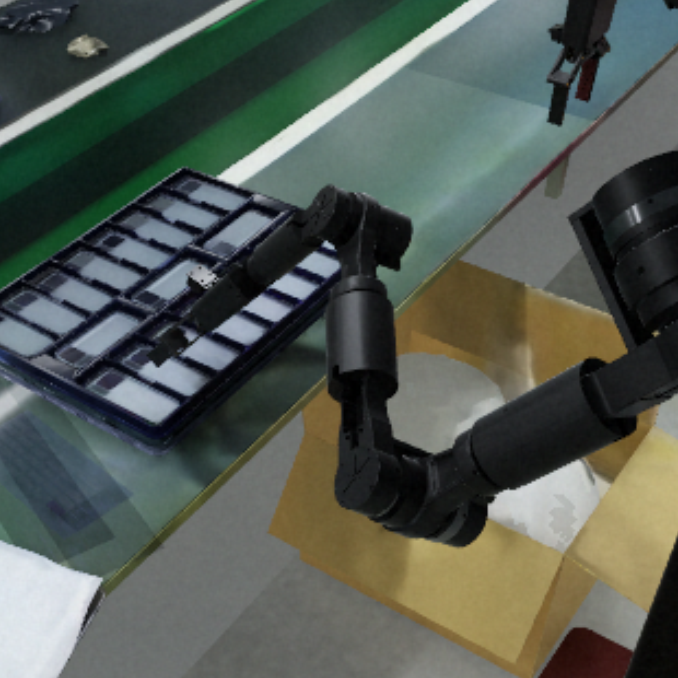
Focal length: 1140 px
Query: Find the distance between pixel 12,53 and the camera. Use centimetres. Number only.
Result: 243
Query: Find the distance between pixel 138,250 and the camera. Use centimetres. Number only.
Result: 180
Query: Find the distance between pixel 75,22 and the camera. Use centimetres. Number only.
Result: 256
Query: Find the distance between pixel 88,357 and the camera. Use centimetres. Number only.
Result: 158
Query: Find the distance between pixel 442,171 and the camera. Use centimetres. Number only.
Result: 209
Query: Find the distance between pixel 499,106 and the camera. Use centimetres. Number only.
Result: 229
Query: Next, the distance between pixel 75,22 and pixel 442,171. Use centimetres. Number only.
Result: 99
